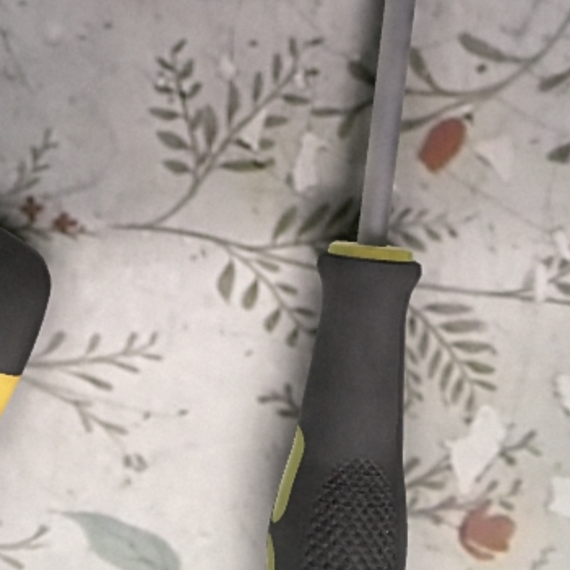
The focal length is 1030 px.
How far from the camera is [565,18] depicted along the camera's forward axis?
0.20 meters

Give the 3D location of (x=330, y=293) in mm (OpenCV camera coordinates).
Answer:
(8, 2, 183)

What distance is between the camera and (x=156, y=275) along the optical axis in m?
0.19

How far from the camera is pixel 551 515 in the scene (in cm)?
21.7

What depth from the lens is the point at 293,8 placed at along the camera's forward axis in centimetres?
18.7

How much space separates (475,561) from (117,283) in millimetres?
95

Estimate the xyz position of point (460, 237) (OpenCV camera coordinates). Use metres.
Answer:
(0.033, -0.009, 0.201)

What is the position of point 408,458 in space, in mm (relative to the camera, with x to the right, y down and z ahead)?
(25, 35, 208)

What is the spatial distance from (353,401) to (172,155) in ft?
0.18

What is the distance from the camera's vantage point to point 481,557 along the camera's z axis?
0.22 m

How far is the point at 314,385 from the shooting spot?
18.5 cm

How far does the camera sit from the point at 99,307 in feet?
0.62

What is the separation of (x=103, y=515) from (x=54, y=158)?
7.0 cm

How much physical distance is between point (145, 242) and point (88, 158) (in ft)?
0.06

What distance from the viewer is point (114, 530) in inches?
7.82

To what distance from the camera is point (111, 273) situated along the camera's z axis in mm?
189
